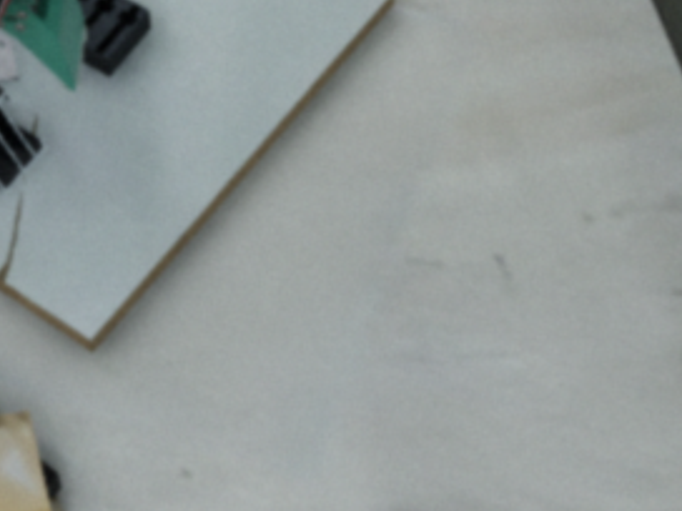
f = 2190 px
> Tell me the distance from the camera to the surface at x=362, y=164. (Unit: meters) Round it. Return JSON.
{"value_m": 1.14}
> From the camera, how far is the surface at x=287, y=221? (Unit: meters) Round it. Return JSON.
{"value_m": 1.13}
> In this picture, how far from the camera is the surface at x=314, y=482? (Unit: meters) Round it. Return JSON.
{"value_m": 1.06}
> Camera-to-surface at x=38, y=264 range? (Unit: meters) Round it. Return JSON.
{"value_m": 1.09}
